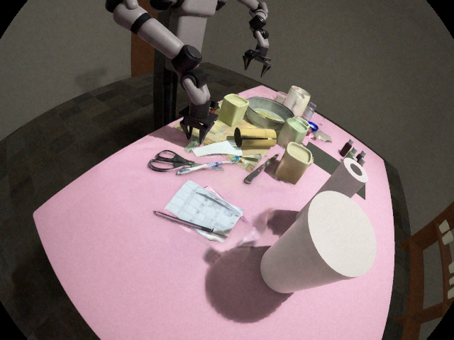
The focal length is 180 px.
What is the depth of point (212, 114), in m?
0.511
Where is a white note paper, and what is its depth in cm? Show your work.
Position in the image: (223, 219)
Endpoints: (175, 194), (233, 226)
Size in the image = √((233 - 175)² + (226 - 194)²) = 66 px
True size ≈ 16.0 cm
Distance from the camera = focal length · true size / size in the image = 180 · 16.0 / 66 = 43.6 cm
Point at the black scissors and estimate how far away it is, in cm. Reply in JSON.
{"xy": [181, 163], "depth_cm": 49.1}
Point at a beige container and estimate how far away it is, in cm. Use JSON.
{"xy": [300, 154], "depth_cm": 51.0}
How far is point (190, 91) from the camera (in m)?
0.416
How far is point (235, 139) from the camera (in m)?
0.621
